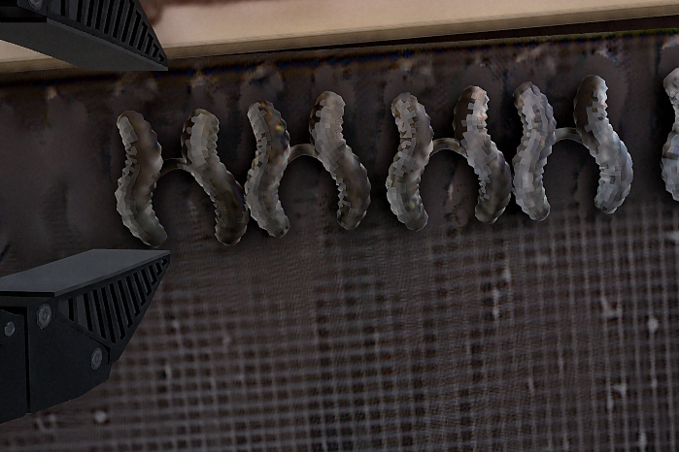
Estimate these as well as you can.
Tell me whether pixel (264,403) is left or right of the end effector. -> Right
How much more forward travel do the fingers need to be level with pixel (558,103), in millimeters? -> About 40 millimeters
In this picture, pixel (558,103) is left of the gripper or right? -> Right
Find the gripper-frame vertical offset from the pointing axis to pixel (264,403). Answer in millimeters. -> Down: 102 millimeters
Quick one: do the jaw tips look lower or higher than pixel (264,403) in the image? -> Higher
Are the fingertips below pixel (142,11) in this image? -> Yes
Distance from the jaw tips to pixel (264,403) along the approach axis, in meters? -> About 0.035 meters
